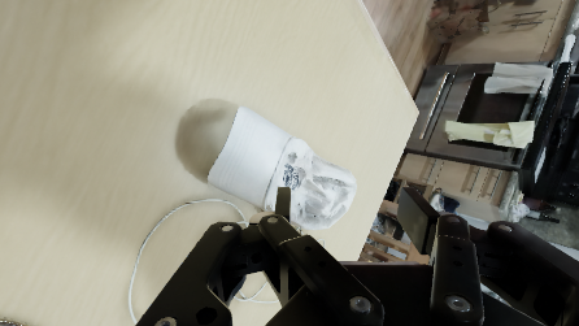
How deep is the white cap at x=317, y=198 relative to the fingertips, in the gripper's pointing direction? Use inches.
10.1 inches.
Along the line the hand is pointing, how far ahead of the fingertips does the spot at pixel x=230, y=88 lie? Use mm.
210 millimeters.
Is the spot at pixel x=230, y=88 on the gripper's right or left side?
Left.
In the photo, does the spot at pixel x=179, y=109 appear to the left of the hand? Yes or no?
Yes.
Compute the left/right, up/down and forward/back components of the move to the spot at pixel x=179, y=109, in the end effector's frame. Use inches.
6.1 inches to the left, 1.2 inches up, 6.4 inches forward.
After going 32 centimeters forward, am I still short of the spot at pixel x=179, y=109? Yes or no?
No.
